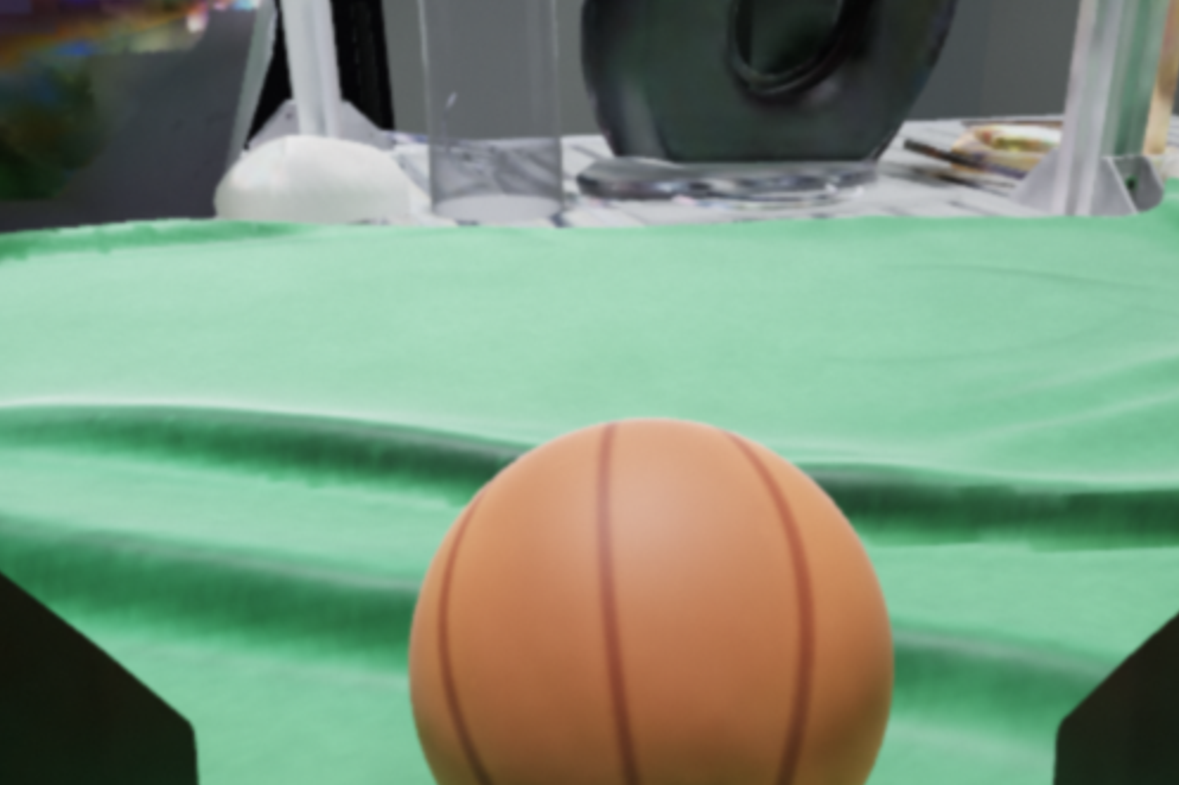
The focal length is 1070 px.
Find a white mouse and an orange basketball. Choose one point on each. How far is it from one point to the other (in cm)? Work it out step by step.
White mouse: at (252, 190), depth ≈ 50.4 cm
Orange basketball: at (670, 617), depth ≈ 10.6 cm
Offset across the image ≈ 22.9 cm
Depth offset = 50.4 - 10.6 = 39.8 cm
Distance = √(offset across the image² + depth offset²) = √(22.9² + 39.8²) = 45.9 cm
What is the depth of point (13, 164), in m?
0.446
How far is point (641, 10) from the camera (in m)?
0.595
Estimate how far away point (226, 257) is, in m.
0.442
